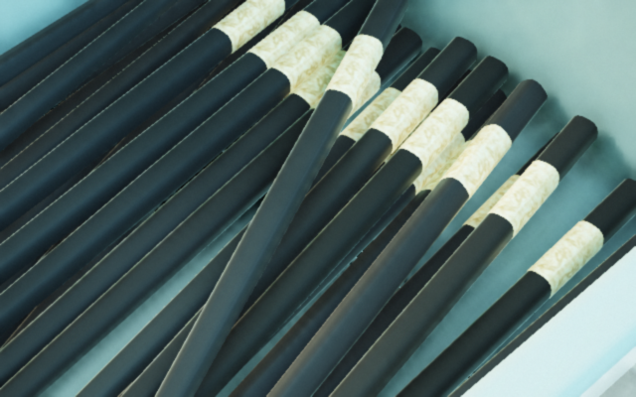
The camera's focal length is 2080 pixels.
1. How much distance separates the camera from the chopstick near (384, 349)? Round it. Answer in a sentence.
The camera is separated from the chopstick near (384, 349) by 45 centimetres.
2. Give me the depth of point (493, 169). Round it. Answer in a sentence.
Point (493, 169) appears at a camera distance of 50 centimetres.
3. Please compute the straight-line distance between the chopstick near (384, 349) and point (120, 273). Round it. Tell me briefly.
Straight-line distance, the chopstick near (384, 349) to point (120, 273): 6 centimetres.
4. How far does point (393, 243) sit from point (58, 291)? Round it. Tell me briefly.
Straight-line distance, point (58, 291) to point (393, 243): 8 centimetres.
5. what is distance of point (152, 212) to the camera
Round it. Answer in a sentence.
The estimated depth of point (152, 212) from the camera is 49 centimetres.
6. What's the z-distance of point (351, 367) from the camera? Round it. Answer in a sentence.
From the lens, point (351, 367) is about 45 centimetres away.
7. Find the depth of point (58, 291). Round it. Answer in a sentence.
The estimated depth of point (58, 291) from the camera is 47 centimetres.
